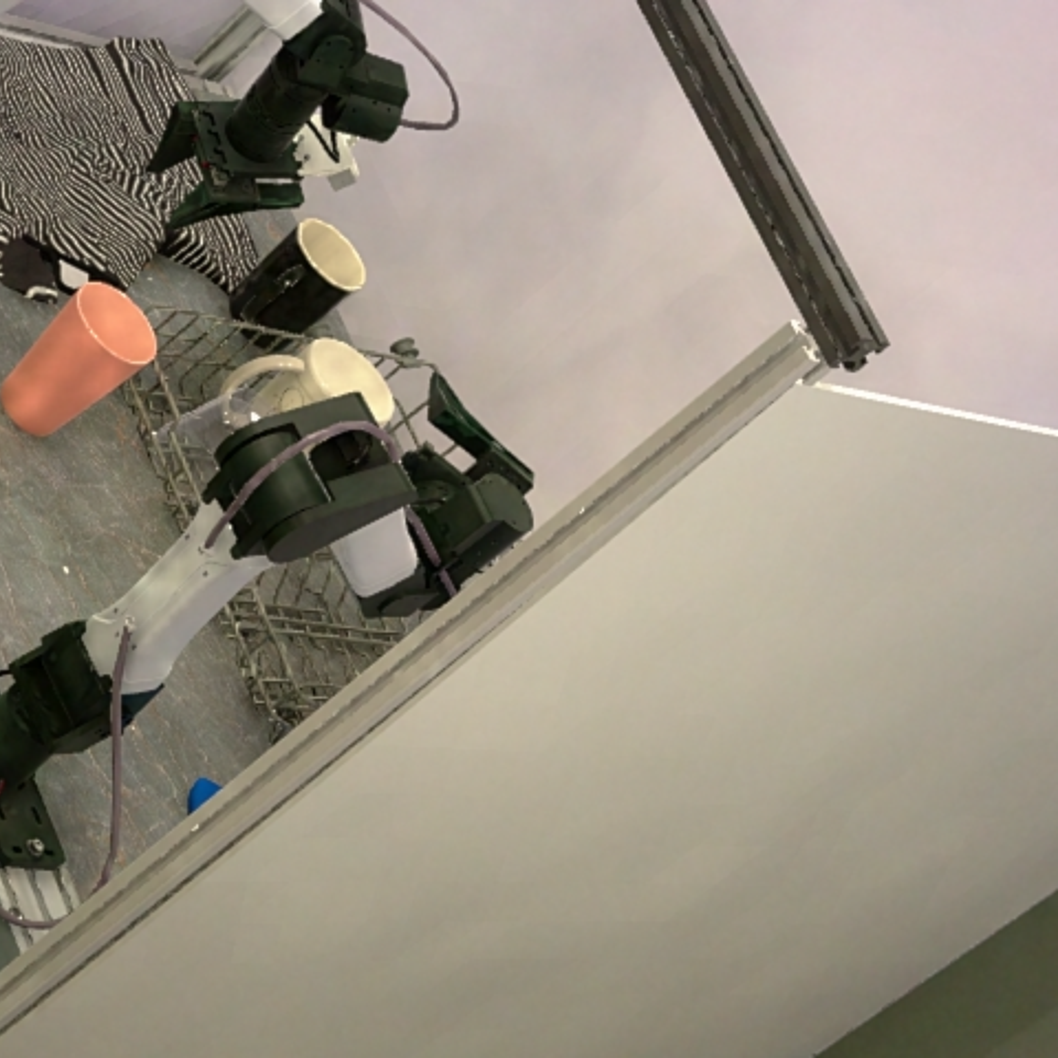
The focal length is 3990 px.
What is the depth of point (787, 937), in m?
3.286
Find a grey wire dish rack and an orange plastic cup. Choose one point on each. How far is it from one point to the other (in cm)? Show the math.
Grey wire dish rack: pixel (276, 697), depth ≈ 351.4 cm
Orange plastic cup: pixel (62, 382), depth ≈ 345.9 cm
Gap in the image plane ≈ 33.1 cm
Depth gap = 351.4 − 345.9 = 5.5 cm
Straight-line distance = √(gap in the image plane² + depth gap²) = √(33.1² + 5.5²) = 33.6 cm
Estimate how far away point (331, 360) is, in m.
3.690
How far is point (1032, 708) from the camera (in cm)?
303.1
